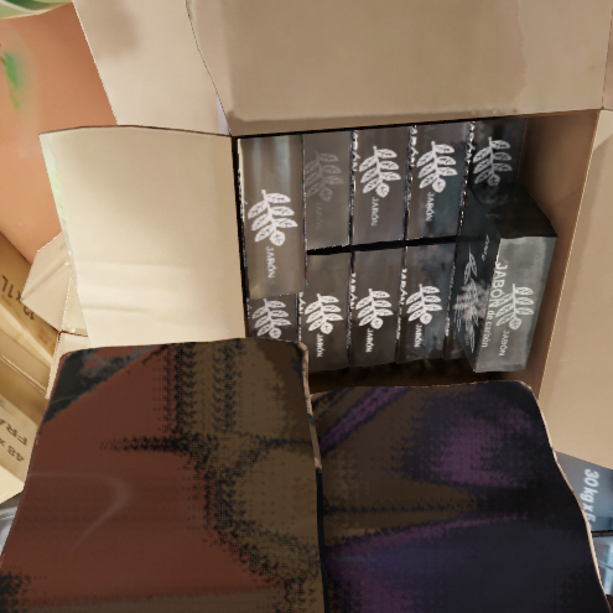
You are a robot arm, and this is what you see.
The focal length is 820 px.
1. how far away is point (296, 590) from point (578, 62)
In centimetres, please.
37.7
2. Is point (266, 369) nearer the camera than point (547, 408) is? Answer yes or no.
Yes
3. Where along the depth axis is point (107, 308), counting from the camera? In centimetres, please.
46.5
4. What distance is the black soap bar at (422, 282) from the camera at? In centimetres, please.
56.0
5. How far does the camera sit from point (331, 531)? In centimetres, please.
10.1
6. How far is point (296, 590) from me, looking through this camera? In centimetres, please.
8.2
